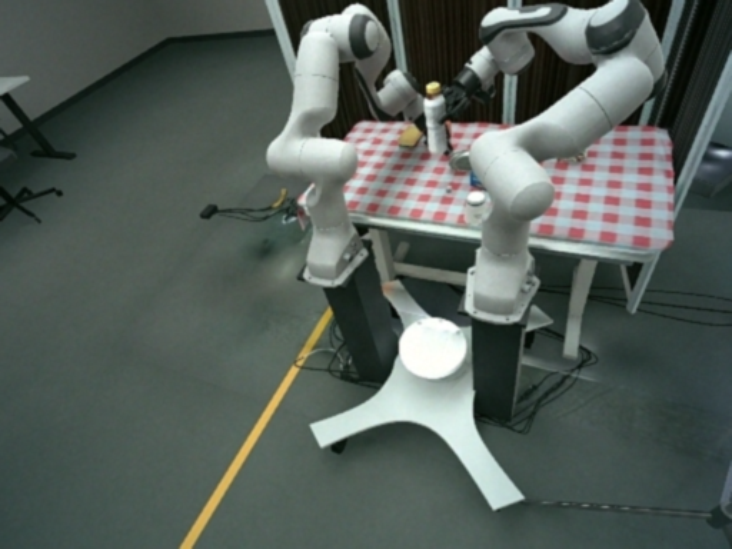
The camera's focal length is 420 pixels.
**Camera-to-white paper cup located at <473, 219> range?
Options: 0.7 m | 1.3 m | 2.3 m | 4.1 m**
1.3 m

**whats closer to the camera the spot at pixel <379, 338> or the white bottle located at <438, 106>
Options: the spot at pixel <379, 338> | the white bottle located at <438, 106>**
the white bottle located at <438, 106>

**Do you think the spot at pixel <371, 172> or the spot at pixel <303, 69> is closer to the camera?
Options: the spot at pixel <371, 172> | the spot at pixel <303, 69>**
the spot at pixel <303, 69>

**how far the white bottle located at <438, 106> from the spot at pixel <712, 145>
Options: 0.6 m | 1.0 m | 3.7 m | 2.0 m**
2.0 m

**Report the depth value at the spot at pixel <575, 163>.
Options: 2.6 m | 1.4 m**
1.4 m

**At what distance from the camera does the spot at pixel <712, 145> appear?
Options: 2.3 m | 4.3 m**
2.3 m

